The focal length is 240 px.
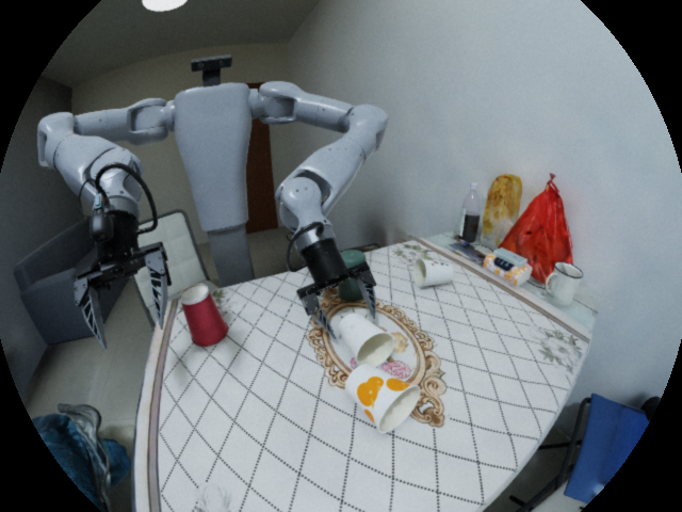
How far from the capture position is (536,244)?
56.3cm

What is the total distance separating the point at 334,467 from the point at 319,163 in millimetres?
508

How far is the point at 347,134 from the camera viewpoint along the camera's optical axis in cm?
51.7

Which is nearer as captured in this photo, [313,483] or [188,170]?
[313,483]

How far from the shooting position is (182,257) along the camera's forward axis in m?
1.12

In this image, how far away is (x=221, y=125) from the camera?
516 mm

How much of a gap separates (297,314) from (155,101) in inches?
26.55

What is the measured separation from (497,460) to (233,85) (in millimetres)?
923

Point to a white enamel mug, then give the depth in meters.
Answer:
(563, 293), 0.437 meters

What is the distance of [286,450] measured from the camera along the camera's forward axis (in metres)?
0.24

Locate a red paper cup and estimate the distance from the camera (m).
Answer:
(210, 334), 0.413 m

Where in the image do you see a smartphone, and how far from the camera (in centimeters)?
(473, 255), 72.4 centimeters

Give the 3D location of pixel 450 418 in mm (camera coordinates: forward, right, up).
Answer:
(271, 159, -236)

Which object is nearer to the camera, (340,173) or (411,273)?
(340,173)

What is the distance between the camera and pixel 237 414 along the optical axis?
0.945 ft

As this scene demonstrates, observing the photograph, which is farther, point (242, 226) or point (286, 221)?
point (242, 226)

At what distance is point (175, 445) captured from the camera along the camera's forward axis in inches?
8.49

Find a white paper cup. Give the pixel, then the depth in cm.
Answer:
(375, 340), 41.7 cm

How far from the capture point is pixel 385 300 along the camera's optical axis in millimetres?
556

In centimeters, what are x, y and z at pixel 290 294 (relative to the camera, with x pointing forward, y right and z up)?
(58.8, -12.6, -9.7)

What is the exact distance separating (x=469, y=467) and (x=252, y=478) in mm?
277
